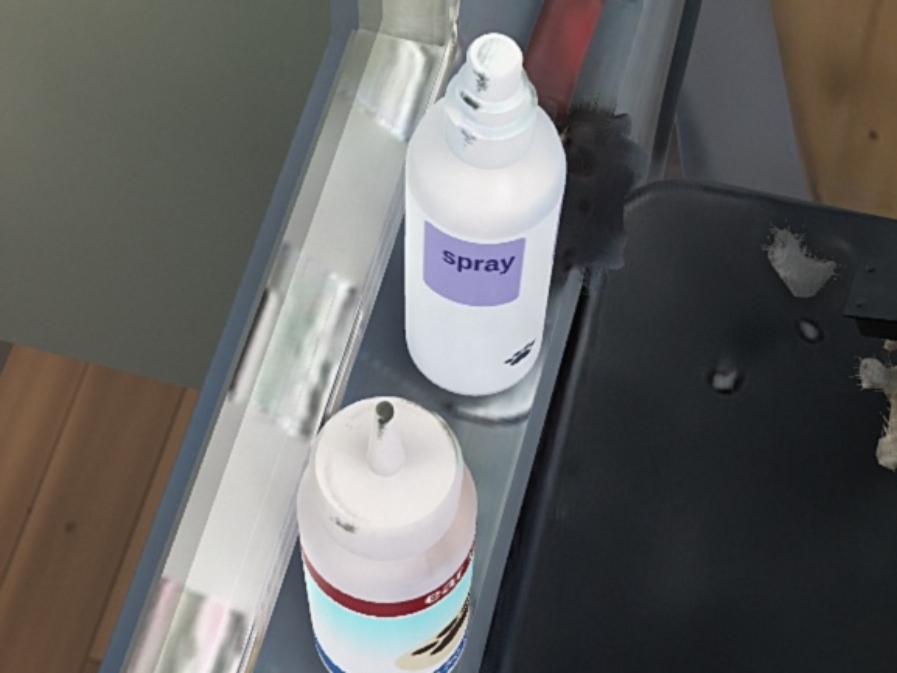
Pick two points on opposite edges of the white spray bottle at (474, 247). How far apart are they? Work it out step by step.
Physical size ≈ 4.7 cm
Opposite edges: (405, 241), (553, 255)
Size in the image = √((553 − 405)² + (255 − 241)²) = 149 px
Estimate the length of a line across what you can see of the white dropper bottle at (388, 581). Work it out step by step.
Physical size ≈ 4.8 cm
Opposite edges: (306, 584), (470, 580)
Size in the image = √((470 − 306)² + (584 − 580)²) = 164 px
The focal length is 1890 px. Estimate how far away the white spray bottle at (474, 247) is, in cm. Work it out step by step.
Distance = focal length × physical size / size in the image = 1890 × 4.7 / 149 = 59.6 cm
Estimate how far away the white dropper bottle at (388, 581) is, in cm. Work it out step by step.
Distance = focal length × physical size / size in the image = 1890 × 4.8 / 164 = 55.3 cm
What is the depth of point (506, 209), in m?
0.558
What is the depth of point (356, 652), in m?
0.580
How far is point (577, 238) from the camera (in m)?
0.694
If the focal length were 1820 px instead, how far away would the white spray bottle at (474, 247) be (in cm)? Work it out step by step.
Distance = focal length × physical size / size in the image = 1820 × 4.7 / 149 = 57.4 cm
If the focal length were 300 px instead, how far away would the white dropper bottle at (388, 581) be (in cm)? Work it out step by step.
Distance = focal length × physical size / size in the image = 300 × 4.8 / 164 = 8.8 cm
